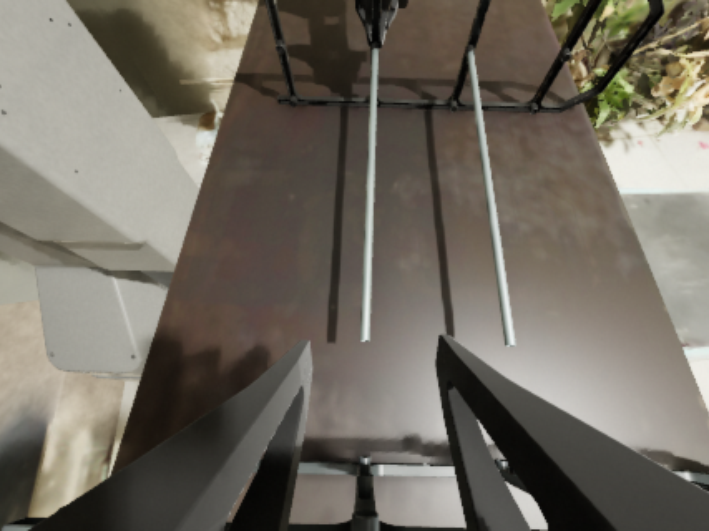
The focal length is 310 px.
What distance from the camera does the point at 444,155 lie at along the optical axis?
0.445 m

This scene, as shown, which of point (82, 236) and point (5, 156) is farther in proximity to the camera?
point (82, 236)

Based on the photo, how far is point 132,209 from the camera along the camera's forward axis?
0.438 meters

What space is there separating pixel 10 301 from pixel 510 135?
1691 mm

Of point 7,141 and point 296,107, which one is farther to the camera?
point 296,107

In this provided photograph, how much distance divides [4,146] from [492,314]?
1.664 ft

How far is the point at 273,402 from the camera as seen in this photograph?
0.222 ft

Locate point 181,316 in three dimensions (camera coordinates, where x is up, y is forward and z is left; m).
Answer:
(-0.057, 0.354, 0.194)

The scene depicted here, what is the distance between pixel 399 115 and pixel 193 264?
1.219 feet

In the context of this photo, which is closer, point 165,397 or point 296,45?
point 165,397

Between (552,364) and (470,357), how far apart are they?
1.019 ft

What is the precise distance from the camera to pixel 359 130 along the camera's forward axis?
18.50 inches

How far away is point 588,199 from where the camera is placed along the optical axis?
405 millimetres

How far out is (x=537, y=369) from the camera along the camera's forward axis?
31.7 cm

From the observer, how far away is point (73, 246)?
1.629ft

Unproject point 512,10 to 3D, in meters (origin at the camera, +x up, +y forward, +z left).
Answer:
(0.512, 0.600, -0.318)

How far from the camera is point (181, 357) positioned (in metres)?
0.335
